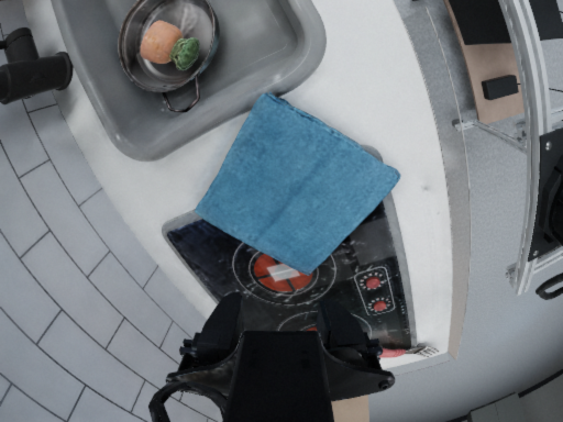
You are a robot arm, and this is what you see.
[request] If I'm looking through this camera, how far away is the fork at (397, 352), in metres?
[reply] 0.256 metres
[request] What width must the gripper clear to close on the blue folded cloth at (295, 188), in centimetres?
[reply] 10.3 centimetres
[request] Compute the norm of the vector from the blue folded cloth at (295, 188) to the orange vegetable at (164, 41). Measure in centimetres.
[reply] 15.8 centimetres
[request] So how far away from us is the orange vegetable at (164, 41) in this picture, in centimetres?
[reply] 15.9 centimetres
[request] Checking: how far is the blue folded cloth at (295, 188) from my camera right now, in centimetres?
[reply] 17.0 centimetres
